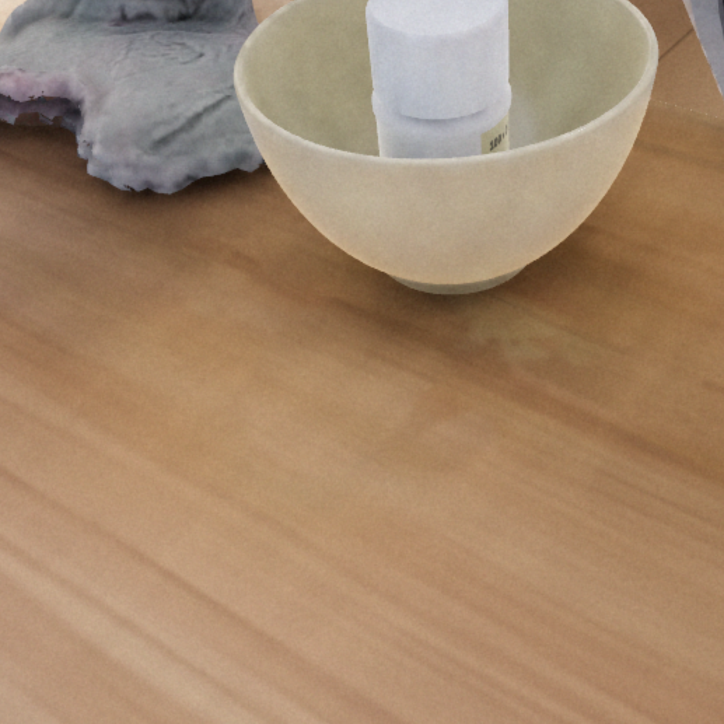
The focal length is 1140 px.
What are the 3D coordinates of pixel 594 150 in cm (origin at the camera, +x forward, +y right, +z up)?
(27.1, 5.6, 5.1)

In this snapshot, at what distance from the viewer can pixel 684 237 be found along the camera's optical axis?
0.34 metres

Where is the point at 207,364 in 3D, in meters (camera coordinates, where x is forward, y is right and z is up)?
(0.317, -0.043, -0.001)

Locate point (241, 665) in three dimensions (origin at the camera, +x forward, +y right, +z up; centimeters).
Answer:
(24.6, -2.5, -6.4)

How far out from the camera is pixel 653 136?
1.246 feet

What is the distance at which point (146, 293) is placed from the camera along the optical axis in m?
0.34

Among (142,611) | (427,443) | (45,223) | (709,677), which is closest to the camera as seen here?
(709,677)

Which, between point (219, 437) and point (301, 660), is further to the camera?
point (219, 437)

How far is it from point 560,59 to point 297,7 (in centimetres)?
8.1

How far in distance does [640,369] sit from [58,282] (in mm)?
177

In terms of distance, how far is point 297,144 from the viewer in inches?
10.74

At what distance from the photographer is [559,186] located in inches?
10.77

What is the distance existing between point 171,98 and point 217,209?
0.04m

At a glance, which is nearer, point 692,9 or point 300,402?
point 300,402

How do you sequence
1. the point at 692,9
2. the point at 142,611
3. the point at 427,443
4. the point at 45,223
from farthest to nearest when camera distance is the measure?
the point at 692,9
the point at 45,223
the point at 427,443
the point at 142,611

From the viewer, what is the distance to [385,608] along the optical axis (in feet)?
0.83

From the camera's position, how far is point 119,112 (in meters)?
0.38

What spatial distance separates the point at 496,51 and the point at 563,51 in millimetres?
63

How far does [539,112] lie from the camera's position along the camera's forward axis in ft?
1.14

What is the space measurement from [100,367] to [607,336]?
0.463 ft

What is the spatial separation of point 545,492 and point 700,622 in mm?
48

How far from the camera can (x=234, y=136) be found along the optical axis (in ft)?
1.25

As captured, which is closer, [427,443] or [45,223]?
[427,443]
